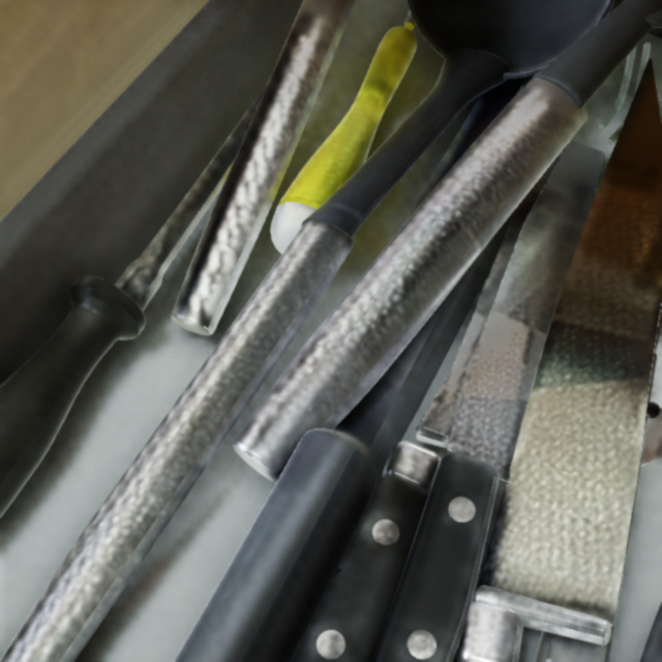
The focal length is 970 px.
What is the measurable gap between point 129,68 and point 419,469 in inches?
7.29

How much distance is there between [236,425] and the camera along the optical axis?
303 mm

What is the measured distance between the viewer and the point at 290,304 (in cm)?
28.8

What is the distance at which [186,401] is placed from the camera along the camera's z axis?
27.4 centimetres

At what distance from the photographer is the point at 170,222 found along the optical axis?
1.043 feet

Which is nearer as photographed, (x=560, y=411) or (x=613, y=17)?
(x=560, y=411)

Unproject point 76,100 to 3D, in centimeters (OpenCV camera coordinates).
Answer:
(-8.8, -7.9, 33.3)

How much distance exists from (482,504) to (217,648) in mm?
83

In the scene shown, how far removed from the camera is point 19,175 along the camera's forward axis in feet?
1.056

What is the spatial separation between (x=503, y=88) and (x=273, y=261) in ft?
0.380

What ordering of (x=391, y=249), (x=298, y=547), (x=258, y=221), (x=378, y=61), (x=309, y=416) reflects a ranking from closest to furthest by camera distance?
(x=298, y=547), (x=309, y=416), (x=391, y=249), (x=258, y=221), (x=378, y=61)

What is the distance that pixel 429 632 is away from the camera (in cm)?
24.9

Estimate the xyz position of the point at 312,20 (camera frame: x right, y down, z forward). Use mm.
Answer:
(-6, -107, 334)

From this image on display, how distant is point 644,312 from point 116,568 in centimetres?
16.9

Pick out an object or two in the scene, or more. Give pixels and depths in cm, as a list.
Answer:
- silver utensil [189,427]: 26.8 cm
- black handled knife [562,459]: 27.6 cm
- black handled sharpening rod [52,383]: 28.0 cm

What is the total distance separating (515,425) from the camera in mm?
290

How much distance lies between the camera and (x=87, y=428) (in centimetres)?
30.1

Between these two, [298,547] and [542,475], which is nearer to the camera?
[298,547]
